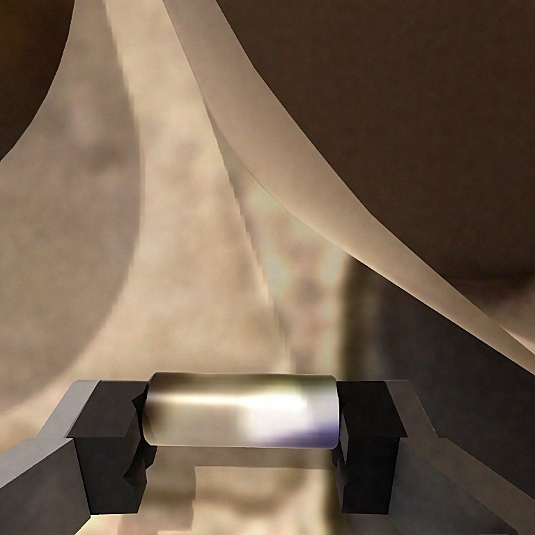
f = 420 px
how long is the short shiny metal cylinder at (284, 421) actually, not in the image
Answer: 0.036 m.
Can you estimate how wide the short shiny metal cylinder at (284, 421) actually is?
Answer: 0.013 m.
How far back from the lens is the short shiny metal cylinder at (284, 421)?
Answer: 0.078 m.
